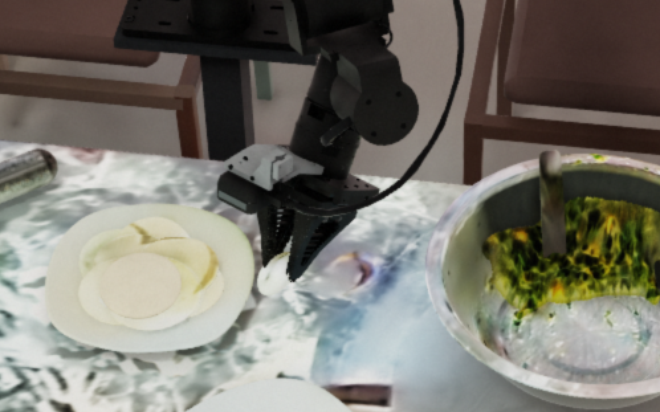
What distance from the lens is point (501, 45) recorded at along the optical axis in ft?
9.436

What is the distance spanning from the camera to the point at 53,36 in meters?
2.500

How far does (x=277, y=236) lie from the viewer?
187.6cm

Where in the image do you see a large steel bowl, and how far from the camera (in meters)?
(630, 358), 1.875 meters

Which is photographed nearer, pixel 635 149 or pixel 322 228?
pixel 322 228

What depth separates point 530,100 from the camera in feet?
7.960

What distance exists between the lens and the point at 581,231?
1948mm

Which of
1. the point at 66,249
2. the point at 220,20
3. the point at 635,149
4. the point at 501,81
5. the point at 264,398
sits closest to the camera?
the point at 264,398

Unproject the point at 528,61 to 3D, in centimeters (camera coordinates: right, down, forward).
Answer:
(22.7, -16.5, 244.0)

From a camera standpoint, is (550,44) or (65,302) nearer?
(65,302)

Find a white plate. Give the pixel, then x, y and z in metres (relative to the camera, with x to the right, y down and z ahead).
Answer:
(66, 274), at (-0.240, 0.063, 1.959)

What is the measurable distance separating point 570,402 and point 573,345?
101mm

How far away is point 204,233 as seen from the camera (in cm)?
199.4

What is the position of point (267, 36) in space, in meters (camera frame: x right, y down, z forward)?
(-0.064, -0.172, 2.170)

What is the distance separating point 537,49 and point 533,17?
0.058 meters

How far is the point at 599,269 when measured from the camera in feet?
6.359

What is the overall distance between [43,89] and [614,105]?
0.665 meters

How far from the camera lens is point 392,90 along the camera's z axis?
173.3 centimetres

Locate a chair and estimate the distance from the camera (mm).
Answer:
(614, 60), 2438 mm

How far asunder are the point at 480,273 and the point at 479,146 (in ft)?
1.821
